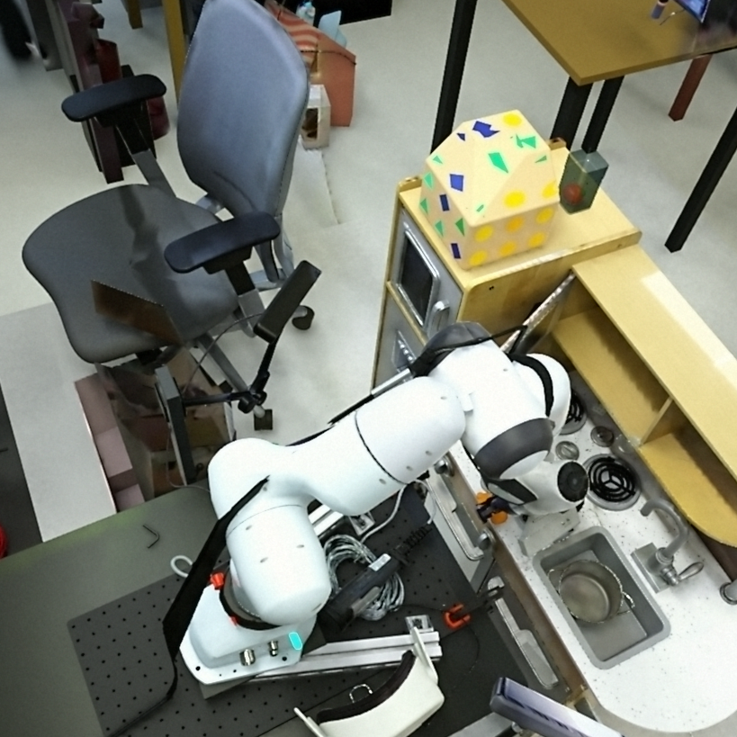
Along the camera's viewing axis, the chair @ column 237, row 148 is 2.03 m out.
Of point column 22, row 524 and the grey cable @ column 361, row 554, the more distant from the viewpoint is point column 22, row 524.
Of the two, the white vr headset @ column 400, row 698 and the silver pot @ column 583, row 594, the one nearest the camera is the white vr headset.
